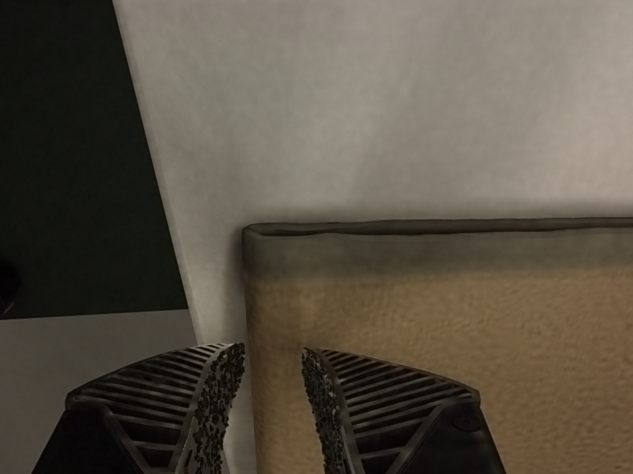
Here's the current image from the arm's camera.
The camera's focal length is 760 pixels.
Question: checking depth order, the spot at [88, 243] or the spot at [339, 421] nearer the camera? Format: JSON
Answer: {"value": "spot at [339, 421]"}

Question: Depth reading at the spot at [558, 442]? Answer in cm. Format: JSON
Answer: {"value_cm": 21.9}

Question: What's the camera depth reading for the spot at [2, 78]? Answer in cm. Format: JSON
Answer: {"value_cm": 64.8}

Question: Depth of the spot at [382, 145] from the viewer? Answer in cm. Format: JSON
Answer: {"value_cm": 16.4}

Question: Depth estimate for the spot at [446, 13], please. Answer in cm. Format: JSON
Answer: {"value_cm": 14.5}

